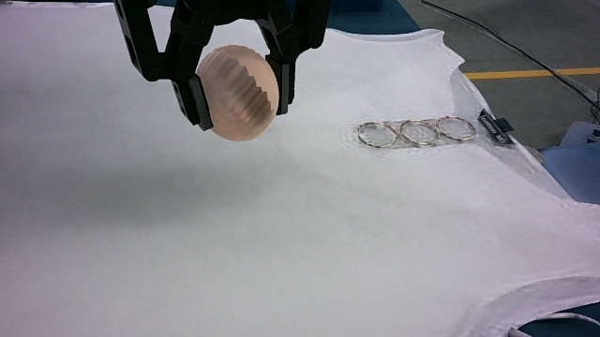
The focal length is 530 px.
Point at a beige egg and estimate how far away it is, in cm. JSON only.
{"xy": [250, 91], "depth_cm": 31.9}
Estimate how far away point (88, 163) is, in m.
0.41
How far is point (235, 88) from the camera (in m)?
0.32
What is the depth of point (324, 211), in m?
0.39
